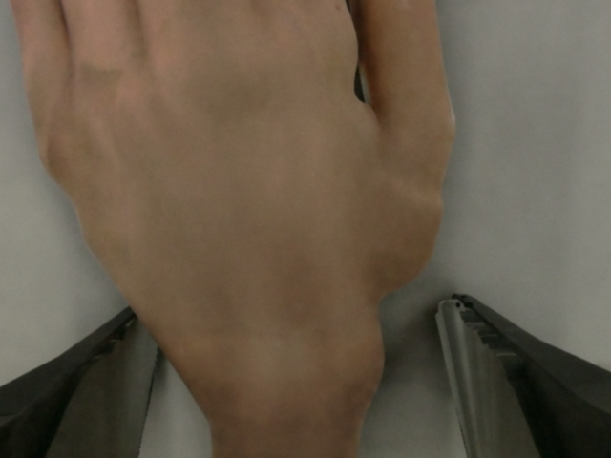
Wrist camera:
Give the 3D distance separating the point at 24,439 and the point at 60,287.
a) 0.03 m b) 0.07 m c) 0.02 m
b
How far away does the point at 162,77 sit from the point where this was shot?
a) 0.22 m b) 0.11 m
b
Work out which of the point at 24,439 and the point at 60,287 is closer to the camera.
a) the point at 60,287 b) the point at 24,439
b
